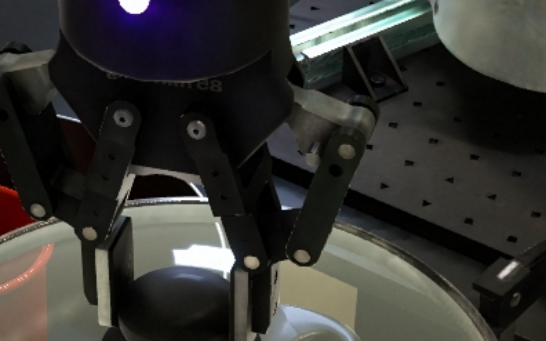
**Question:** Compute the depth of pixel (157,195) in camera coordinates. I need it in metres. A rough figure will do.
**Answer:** That's 0.97 m.

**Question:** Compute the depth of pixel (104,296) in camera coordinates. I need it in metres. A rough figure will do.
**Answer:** That's 0.71 m.

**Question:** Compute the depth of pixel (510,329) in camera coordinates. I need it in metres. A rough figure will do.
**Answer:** That's 0.95 m.

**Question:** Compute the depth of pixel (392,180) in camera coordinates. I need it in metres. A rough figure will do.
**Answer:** That's 1.04 m.

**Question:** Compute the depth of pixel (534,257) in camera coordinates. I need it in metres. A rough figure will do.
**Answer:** That's 0.94 m.

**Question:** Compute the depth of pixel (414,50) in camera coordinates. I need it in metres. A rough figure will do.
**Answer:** That's 1.14 m.

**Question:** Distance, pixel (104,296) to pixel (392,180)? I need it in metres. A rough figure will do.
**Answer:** It's about 0.36 m.

